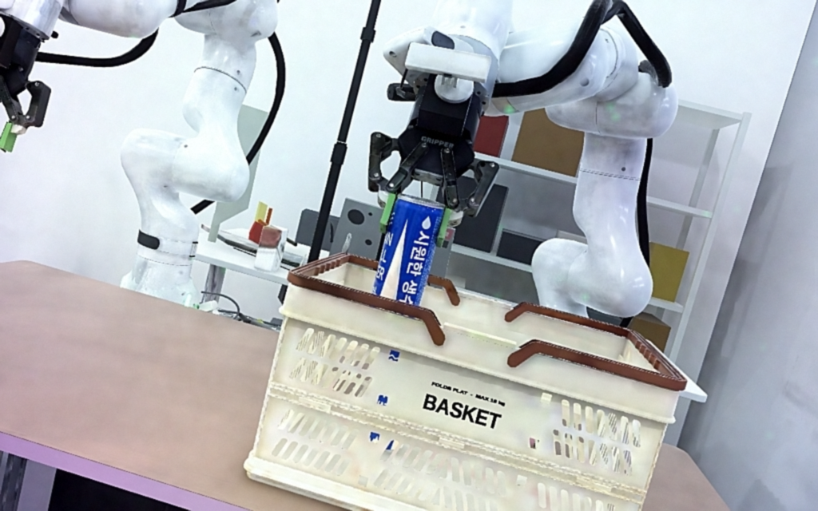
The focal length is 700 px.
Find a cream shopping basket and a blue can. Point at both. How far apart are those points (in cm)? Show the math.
Cream shopping basket: at (463, 435), depth ≈ 66.2 cm
Blue can: at (414, 243), depth ≈ 69.9 cm
Gap across the image ≈ 18.7 cm
Depth gap = 69.9 - 66.2 = 3.7 cm
Distance = √(gap across the image² + depth gap²) = √(18.7² + 3.7²) = 19.1 cm
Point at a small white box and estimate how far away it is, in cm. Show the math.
Position in the image: (268, 255)
Edge pixels: (265, 270), (276, 226)
Apparent size = √((276 - 265)² + (270 - 226)²) = 45 px
Actual size ≈ 12.1 cm
Distance = focal length × actual size / apparent size = 700 × 12.1 / 45 = 188.2 cm
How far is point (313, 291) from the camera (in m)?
0.661
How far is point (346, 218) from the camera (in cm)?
211.7
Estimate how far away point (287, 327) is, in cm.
67.4
